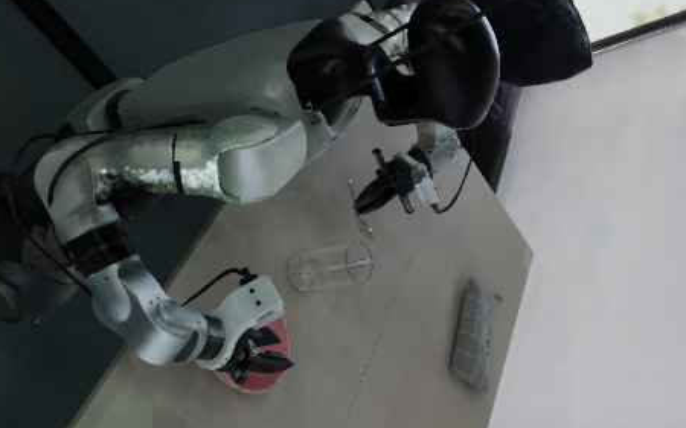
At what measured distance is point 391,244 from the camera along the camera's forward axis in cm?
136.8

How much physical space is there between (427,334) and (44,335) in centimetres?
87.4

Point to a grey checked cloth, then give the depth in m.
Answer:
(479, 309), 1.489 m

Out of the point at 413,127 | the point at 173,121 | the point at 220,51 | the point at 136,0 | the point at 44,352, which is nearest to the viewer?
the point at 173,121

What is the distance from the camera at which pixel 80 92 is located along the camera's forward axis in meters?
1.797

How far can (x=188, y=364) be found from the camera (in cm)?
97.5

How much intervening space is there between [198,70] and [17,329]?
1017 millimetres

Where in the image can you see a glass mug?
[352, 267]

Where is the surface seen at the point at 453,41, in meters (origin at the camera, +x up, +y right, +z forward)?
(0.167, 0.107, 0.682)

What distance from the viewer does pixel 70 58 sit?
168.5 centimetres

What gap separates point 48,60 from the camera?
1.748 meters

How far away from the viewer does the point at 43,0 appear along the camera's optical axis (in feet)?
5.359

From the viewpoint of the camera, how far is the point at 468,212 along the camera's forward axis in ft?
5.273

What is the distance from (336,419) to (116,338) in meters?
0.796

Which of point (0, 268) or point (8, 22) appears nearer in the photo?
point (0, 268)

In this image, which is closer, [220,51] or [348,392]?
[220,51]

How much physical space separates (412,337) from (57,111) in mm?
1039

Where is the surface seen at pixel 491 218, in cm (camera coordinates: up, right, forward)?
(-1.1, 35.4, 168.0)

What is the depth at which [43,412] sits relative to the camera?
158.2 centimetres
